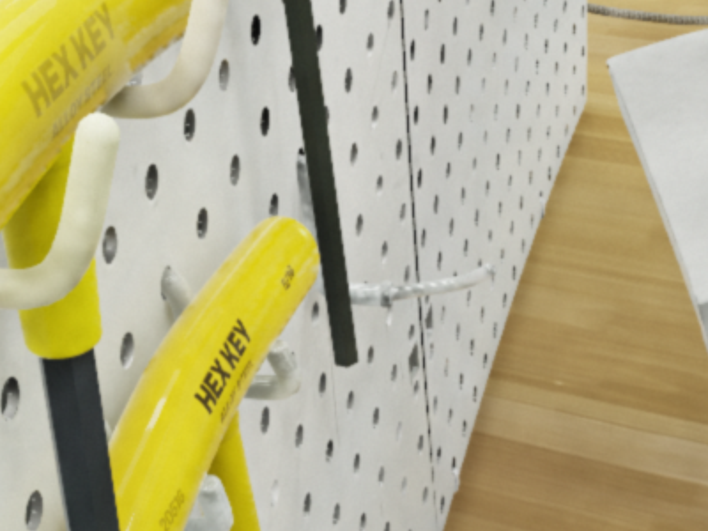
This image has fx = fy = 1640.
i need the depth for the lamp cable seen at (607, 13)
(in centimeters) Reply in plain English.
The camera is 105.2 centimetres from the lamp cable seen at (607, 13).
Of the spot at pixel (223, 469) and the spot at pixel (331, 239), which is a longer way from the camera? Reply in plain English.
The spot at pixel (331, 239) is farther.
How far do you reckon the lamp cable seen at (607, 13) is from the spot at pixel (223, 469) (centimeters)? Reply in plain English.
Approximately 77.0 centimetres.
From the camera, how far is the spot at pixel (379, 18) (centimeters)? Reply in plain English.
51.9 centimetres.
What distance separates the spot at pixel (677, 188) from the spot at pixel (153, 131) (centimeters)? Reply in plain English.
My estimate is 15.3 centimetres.
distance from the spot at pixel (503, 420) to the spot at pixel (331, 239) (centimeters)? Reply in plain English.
About 34.8 centimetres, straight-line.
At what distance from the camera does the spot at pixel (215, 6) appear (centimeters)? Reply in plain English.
Close to 22.6 centimetres.
